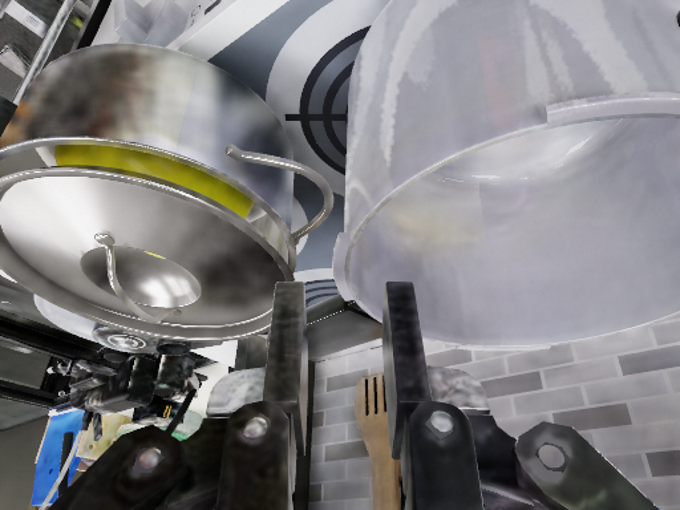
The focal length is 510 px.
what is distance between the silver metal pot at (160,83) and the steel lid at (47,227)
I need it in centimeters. 6.5 centimeters
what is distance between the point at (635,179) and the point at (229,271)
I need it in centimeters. 16.0 centimeters
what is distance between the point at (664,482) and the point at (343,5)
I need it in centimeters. 28.7 centimeters
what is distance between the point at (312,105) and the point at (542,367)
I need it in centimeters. 23.8 centimeters
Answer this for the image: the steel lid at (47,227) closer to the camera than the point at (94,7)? yes
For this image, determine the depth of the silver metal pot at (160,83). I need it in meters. 0.169 meters
